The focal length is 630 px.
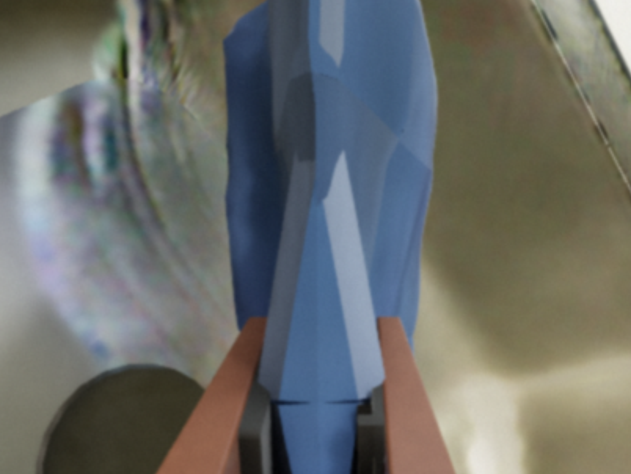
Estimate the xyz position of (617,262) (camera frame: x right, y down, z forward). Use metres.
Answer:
(0.141, 0.012, 0.285)

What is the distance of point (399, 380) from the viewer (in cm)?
9.3

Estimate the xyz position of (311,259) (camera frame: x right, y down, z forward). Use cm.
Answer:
(0.0, 0.3, 9.0)

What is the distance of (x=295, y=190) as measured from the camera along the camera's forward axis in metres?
0.094

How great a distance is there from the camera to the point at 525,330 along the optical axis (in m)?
0.330

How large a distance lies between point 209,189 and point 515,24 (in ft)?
0.530

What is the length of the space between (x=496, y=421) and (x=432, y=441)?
31.6 centimetres

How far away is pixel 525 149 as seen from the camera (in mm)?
284

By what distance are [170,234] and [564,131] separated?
0.184m

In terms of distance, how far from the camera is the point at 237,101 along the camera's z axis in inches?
6.88

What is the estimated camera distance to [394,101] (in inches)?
4.97

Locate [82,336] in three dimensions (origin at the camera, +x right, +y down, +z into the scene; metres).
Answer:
(-0.095, 0.041, 0.263)

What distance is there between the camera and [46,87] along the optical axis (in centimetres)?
28.4

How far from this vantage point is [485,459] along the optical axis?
36.9cm

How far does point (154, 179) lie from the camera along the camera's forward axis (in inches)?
11.99
